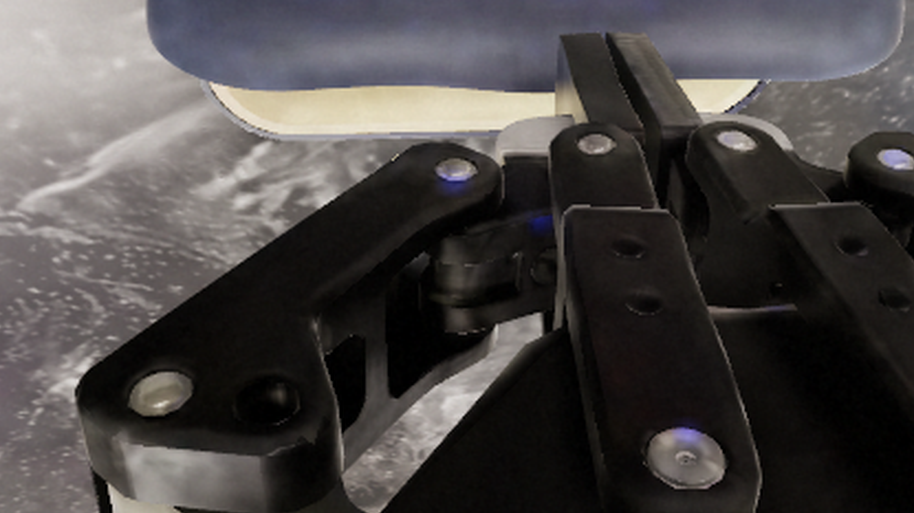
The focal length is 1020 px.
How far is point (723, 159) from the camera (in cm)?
12.6
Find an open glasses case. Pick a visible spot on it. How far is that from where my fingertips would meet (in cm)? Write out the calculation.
Where the fingertips would meet: at (597, 85), depth ≈ 17.5 cm
Open glasses case: at (474, 7), depth ≈ 19.3 cm
Forward = object depth − fingertip depth = 19.3 − 17.5 = 1.8 cm
Right of the fingertips ≈ -2.0 cm
Down from the fingertips ≈ -1.6 cm
Total distance = √(forward² + right² + down²) = √(1.8² + (-2.0)² + (-1.6)²) = 3.1 cm
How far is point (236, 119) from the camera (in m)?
0.279
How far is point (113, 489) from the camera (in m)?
0.092
